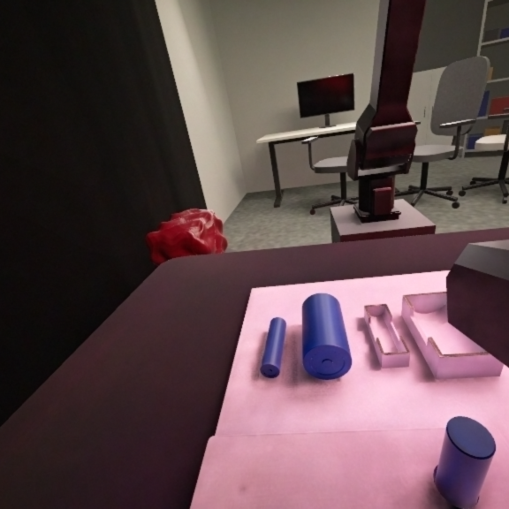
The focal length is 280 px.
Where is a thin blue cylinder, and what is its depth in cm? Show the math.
Location: (274, 345)
Opposite edges: (268, 378), (277, 317)
Apparent size = √((277 - 268)² + (378 - 317)²) = 62 px
Actual size ≈ 5.0 cm
Depth = focal length × actual size / apparent size = 280 × 5.0 / 62 = 22.6 cm
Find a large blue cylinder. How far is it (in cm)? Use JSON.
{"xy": [316, 345], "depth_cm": 17.7}
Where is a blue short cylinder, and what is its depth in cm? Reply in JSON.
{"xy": [474, 444], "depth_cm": 10.2}
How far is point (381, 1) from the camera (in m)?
0.297
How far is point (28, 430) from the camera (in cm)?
19.5
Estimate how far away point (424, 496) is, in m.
0.118
